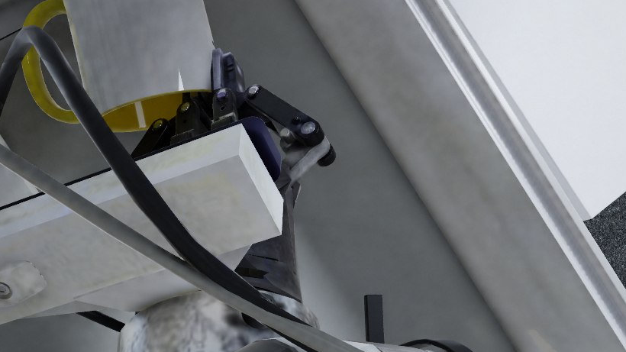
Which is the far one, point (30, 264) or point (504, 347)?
Point (504, 347)

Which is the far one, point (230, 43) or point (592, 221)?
Point (592, 221)

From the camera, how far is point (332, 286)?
~501 millimetres

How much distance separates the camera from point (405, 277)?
~515 millimetres

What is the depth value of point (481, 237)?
~471 millimetres

